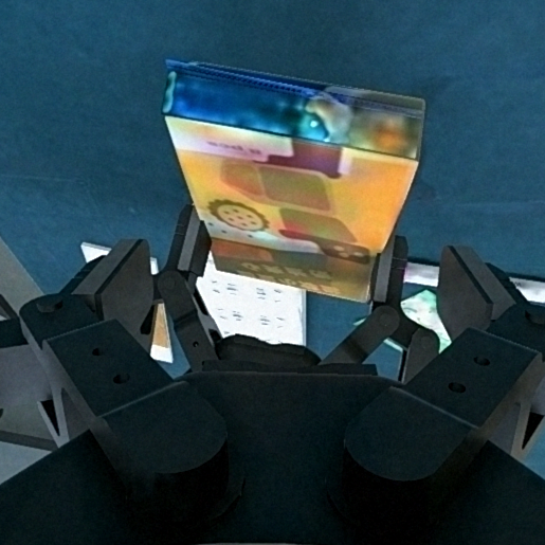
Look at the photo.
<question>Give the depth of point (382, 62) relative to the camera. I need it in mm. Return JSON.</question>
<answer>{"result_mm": 263}</answer>
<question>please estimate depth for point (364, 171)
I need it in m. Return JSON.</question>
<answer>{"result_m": 0.170}</answer>
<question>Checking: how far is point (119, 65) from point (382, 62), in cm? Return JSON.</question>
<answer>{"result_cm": 15.5}</answer>
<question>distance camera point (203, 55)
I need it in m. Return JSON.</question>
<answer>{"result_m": 0.283}</answer>
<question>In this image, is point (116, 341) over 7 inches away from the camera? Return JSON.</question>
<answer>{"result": false}</answer>
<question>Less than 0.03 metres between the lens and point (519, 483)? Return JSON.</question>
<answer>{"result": false}</answer>
